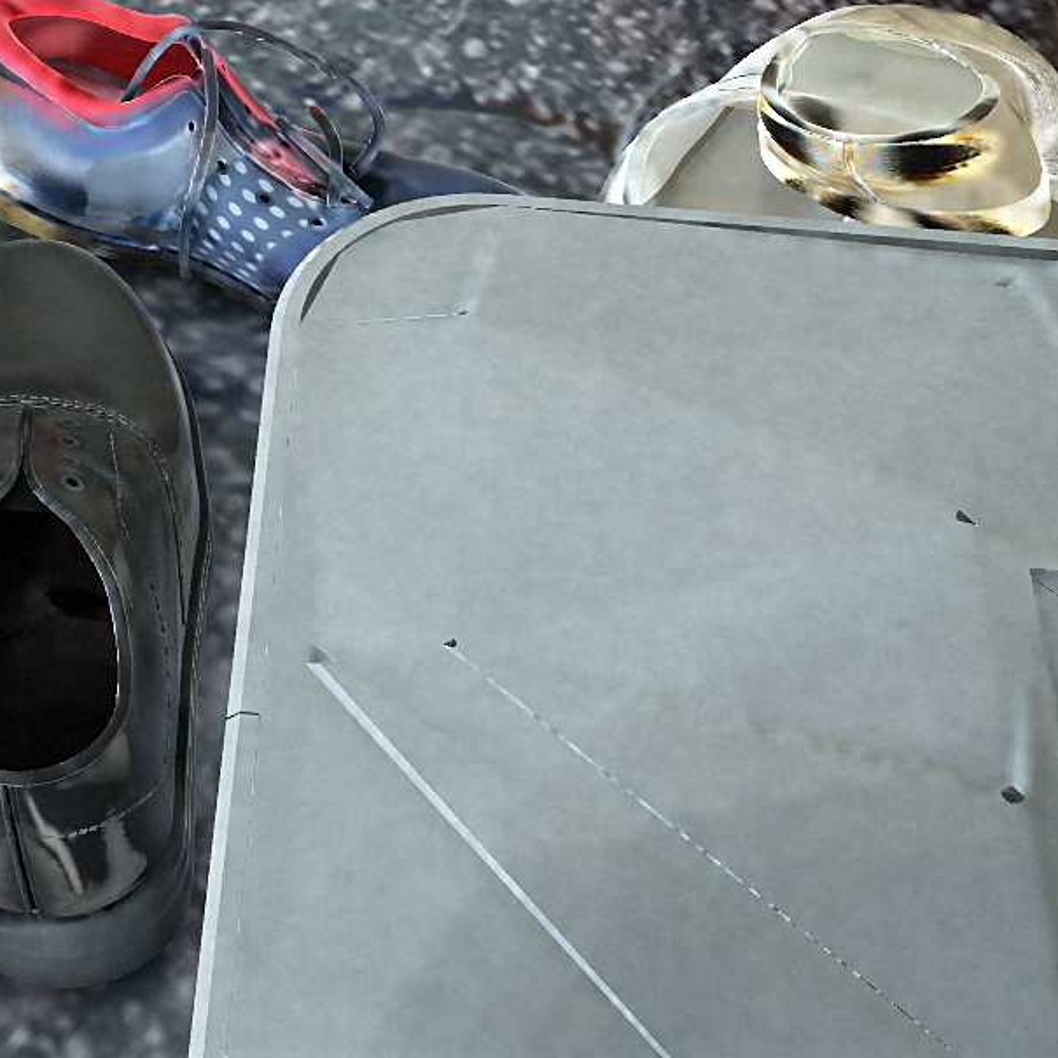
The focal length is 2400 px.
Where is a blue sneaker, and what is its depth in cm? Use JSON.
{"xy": [118, 130], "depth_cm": 83.9}
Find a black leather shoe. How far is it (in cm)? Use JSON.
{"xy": [13, 642], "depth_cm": 73.5}
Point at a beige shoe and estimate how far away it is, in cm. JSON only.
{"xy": [966, 84], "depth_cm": 89.0}
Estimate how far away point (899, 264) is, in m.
0.544
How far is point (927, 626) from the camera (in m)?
0.470
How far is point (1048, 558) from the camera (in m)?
0.484
